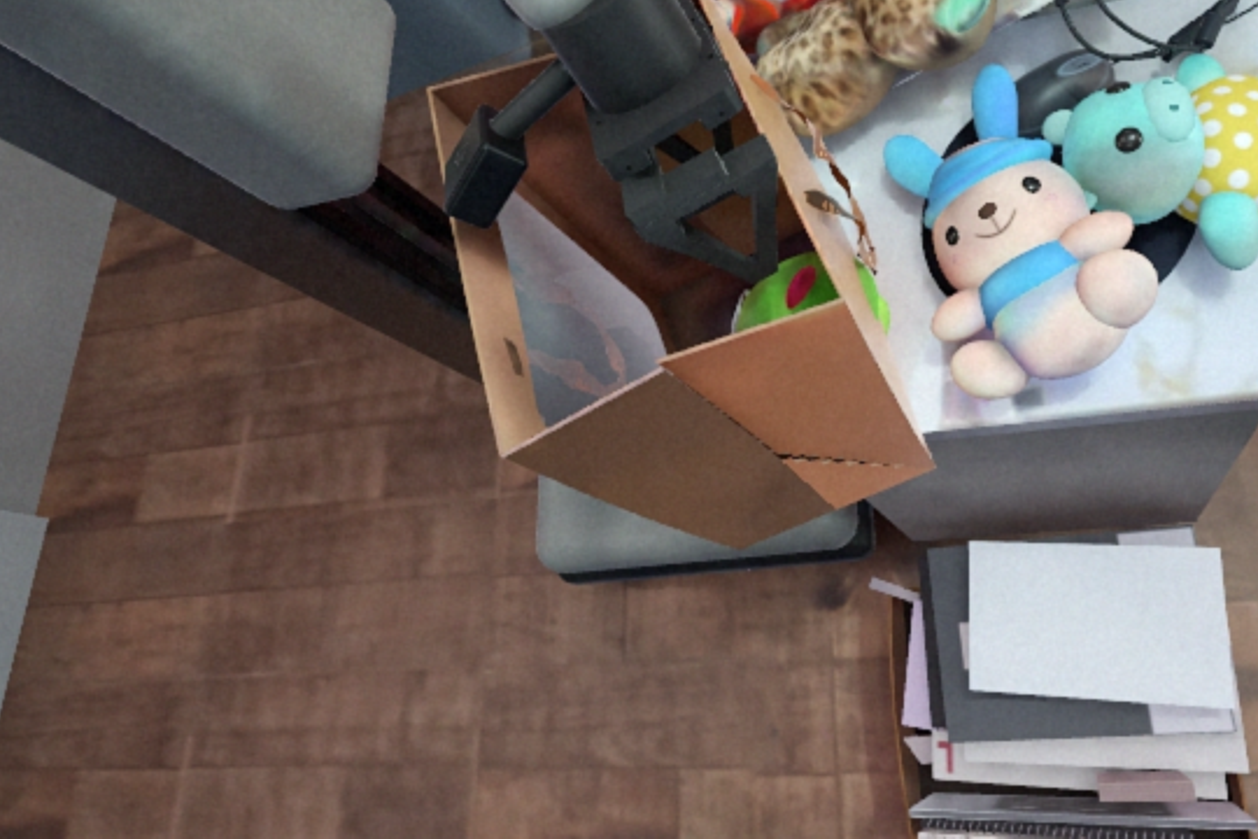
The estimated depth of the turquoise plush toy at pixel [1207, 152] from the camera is 58.6 cm.
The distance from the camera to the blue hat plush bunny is 58.9 cm.
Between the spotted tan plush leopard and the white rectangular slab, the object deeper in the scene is the white rectangular slab.
